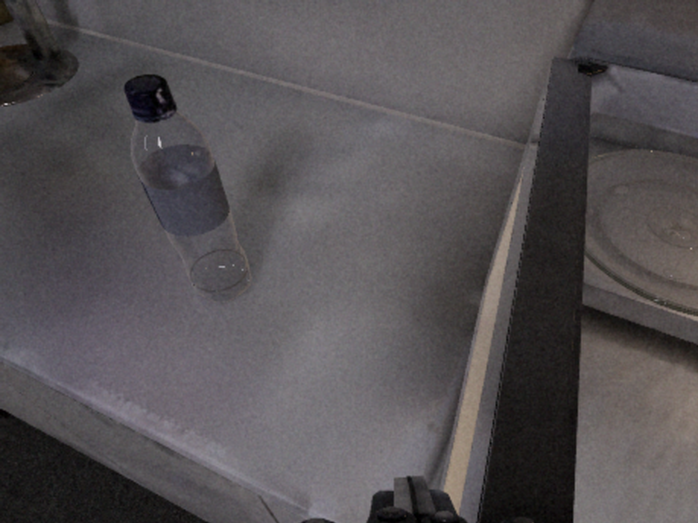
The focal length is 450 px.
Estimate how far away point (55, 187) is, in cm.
59.4
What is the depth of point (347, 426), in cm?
40.4
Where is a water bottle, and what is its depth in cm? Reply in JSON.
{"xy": [190, 196], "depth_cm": 37.4}
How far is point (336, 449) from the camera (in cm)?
39.1
